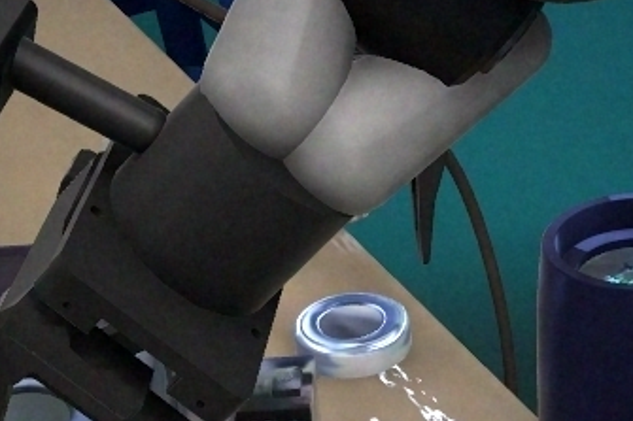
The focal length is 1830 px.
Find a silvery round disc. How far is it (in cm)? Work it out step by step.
Position in the image: (337, 346)
Endpoints: (294, 340), (409, 330)
Size in the image = √((409 - 294)² + (340 - 330)²) = 115 px
Real size ≈ 5.8 cm
Depth = focal length · real size / size in the image = 1830 · 5.8 / 115 = 92.3 cm
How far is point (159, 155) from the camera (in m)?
0.496
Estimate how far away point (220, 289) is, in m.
0.502
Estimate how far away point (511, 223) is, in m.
2.519
